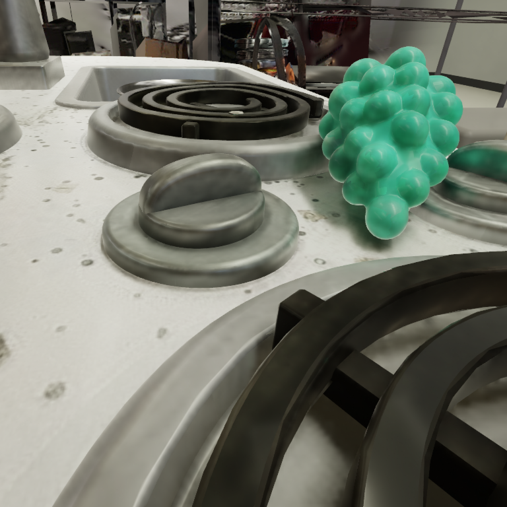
Input: I want to know how far the hob knob at (x=204, y=212) is from the camera.
A: 89 mm
B: 51 mm
Output: A
Input: Let's figure out how wide the hob knob at (x=204, y=212) is.
A: 16 mm
B: 69 mm
C: 33 mm
D: 7 mm
Output: C
